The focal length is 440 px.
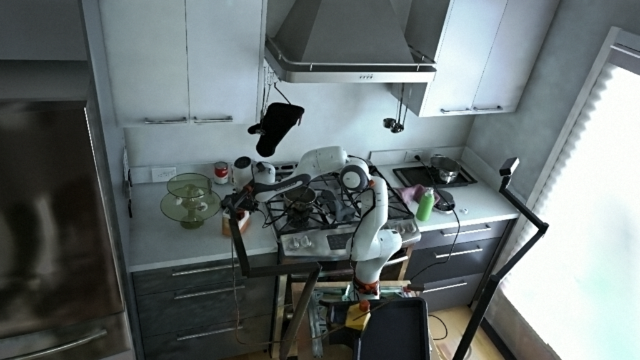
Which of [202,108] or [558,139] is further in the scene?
[558,139]

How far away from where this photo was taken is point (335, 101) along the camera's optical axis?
2519mm

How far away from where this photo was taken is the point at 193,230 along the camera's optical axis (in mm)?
2123

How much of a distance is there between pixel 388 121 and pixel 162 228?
135.2 cm

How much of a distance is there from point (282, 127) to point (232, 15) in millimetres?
550

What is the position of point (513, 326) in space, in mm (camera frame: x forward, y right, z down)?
(2764, 1224, 928)

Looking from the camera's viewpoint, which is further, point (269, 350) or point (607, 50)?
point (269, 350)

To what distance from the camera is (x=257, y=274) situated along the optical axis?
4.721ft

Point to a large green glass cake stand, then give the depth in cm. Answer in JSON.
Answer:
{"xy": [173, 210], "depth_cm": 206.2}

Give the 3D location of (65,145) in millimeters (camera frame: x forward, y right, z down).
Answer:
(1287, -749, -102)

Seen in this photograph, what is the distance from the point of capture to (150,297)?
204.9cm

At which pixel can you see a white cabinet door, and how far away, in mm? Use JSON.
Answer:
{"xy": [514, 47], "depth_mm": 2321}

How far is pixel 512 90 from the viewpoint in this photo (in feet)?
8.172

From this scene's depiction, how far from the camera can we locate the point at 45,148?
4.155 feet

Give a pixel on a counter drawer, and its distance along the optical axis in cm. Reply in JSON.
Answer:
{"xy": [170, 314], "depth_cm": 215.4}

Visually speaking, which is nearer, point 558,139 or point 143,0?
point 143,0

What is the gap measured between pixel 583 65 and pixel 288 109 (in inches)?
58.60

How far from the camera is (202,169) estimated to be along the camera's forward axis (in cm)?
246.3

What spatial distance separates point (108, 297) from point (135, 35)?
3.310 feet

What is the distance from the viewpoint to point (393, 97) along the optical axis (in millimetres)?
2635
